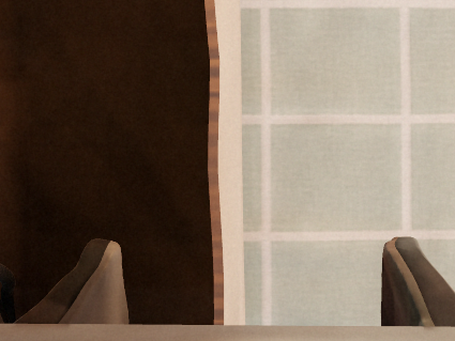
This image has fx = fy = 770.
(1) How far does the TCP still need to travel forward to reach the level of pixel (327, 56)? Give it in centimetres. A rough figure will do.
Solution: 12 cm
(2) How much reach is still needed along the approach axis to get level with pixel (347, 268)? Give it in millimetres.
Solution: 84 mm
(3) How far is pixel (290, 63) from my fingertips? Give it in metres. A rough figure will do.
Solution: 0.12 m
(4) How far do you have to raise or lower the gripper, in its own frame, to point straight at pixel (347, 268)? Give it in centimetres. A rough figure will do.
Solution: 6 cm down
